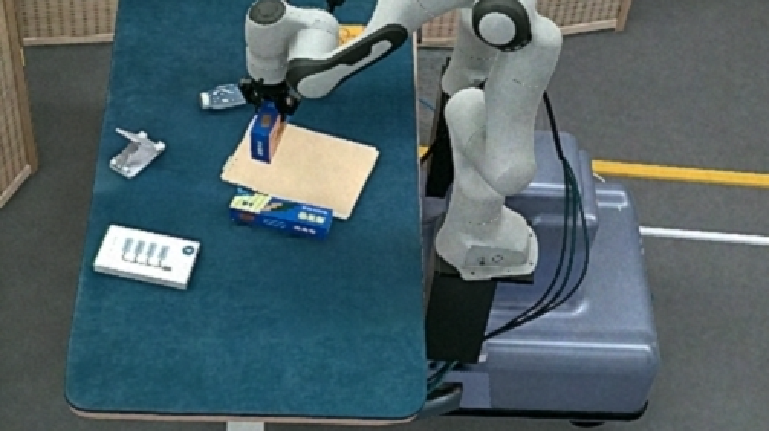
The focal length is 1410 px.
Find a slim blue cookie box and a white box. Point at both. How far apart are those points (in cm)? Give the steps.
Slim blue cookie box: pixel (251, 208), depth ≈ 300.0 cm
White box: pixel (162, 262), depth ≈ 289.9 cm
Gap across the image ≈ 19.9 cm
Depth gap = 300.0 - 289.9 = 10.1 cm
Total distance = √(gap across the image² + depth gap²) = √(19.9² + 10.1²) = 22.3 cm
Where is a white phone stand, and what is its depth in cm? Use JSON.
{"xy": [132, 158], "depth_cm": 308.6}
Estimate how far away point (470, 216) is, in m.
2.911
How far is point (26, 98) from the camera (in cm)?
375.7
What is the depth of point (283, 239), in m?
3.011
